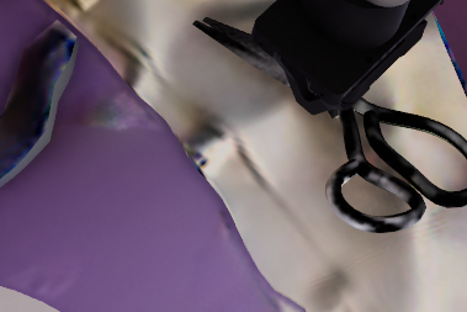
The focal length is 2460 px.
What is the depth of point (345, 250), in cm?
141.4
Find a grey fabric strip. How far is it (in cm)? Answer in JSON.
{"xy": [28, 136], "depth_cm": 146.0}
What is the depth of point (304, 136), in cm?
146.5
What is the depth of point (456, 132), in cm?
143.6
